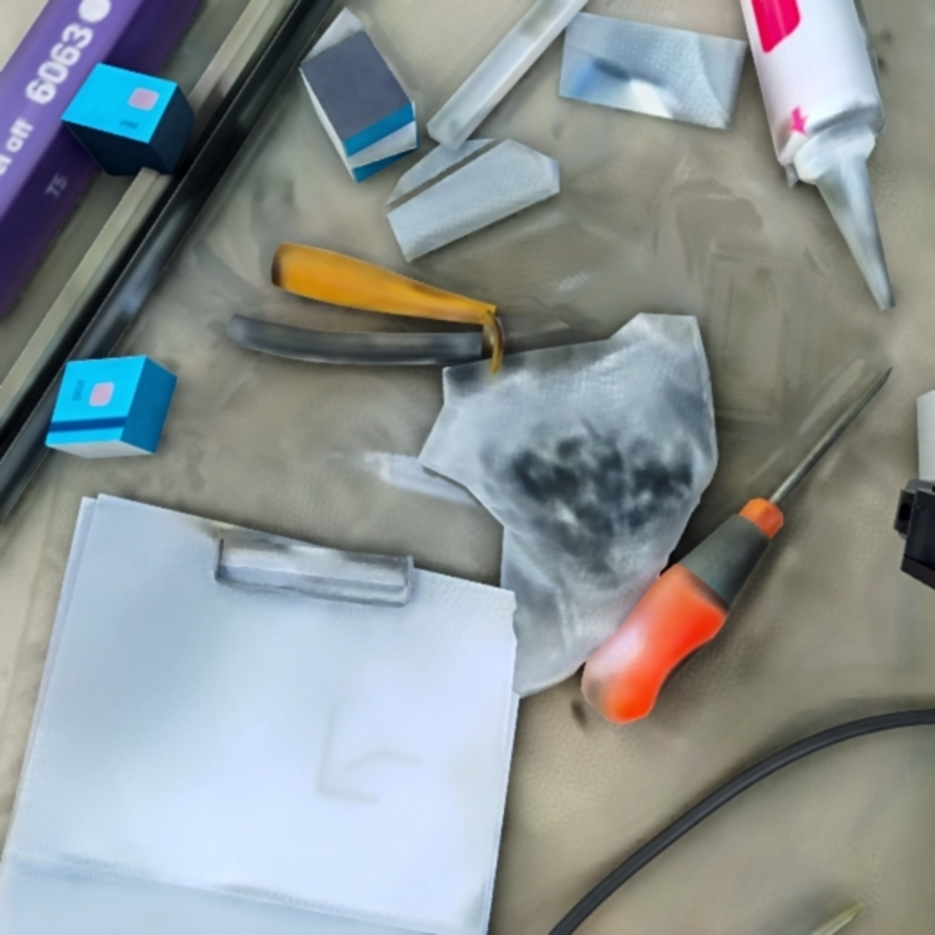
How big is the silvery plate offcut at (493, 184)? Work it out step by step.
Actual size ≈ 9.4 cm
Endpoints: (393, 231), (550, 158)
Size in the image = √((550 − 393)² + (231 − 158)²) = 173 px
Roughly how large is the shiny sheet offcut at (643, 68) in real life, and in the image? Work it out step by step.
Actual size ≈ 9.7 cm
Endpoints: (564, 53), (739, 86)
Size in the image = √((739 − 564)² + (86 − 53)²) = 178 px
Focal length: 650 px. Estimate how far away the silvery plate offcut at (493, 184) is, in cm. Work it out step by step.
Distance from the camera = focal length × actual size / size in the image = 650 × 9.4 / 173 = 35.3 cm
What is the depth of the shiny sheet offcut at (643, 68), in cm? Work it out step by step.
Distance from the camera = focal length × actual size / size in the image = 650 × 9.7 / 178 = 35.4 cm
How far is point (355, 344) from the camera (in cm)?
32.4
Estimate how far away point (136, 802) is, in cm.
29.2
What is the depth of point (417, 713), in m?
0.292
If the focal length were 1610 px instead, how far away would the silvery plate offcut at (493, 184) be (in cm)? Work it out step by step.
Distance from the camera = focal length × actual size / size in the image = 1610 × 9.4 / 173 = 87.5 cm
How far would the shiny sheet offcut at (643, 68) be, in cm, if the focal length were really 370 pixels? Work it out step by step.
Distance from the camera = focal length × actual size / size in the image = 370 × 9.7 / 178 = 20.2 cm
